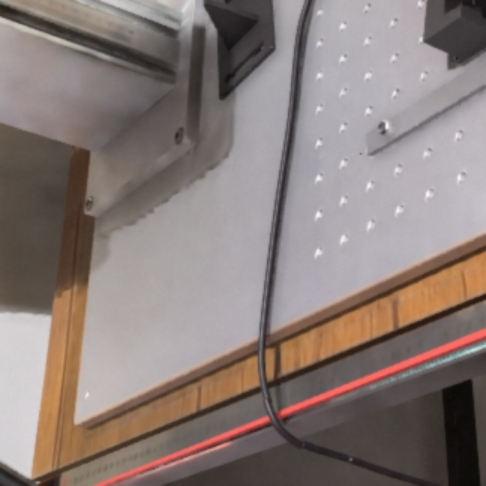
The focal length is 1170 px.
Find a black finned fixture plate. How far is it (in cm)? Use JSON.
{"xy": [252, 26], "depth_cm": 85.8}
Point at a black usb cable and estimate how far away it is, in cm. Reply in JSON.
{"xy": [285, 155], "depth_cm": 76.3}
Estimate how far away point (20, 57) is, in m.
0.89
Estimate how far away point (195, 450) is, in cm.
77.9
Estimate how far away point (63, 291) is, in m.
1.06
